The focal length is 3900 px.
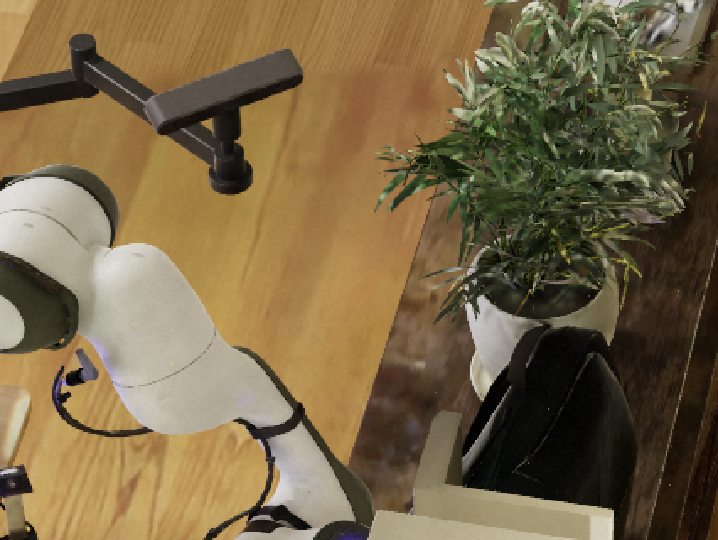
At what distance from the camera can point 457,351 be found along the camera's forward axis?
455.9 centimetres

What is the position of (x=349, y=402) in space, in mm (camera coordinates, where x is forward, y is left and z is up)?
(5583, 13, -189)

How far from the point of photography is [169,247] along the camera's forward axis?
19.122ft

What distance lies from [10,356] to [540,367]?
183.9 cm

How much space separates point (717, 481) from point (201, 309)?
5.859 feet

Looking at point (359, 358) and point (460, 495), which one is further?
point (359, 358)

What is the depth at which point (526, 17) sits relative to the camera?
4.523m

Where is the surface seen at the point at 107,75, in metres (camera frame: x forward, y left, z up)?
(4.273, 0.276, 0.213)

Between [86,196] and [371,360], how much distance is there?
1.987m

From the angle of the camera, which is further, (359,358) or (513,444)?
(359,358)

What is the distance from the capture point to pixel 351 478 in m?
3.817

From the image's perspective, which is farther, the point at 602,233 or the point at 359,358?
the point at 359,358

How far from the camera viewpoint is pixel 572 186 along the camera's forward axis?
165.04 inches

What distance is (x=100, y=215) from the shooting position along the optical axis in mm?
3689

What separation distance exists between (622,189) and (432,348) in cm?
47.0

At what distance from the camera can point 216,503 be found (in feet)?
17.867

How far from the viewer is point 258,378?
372.9 cm
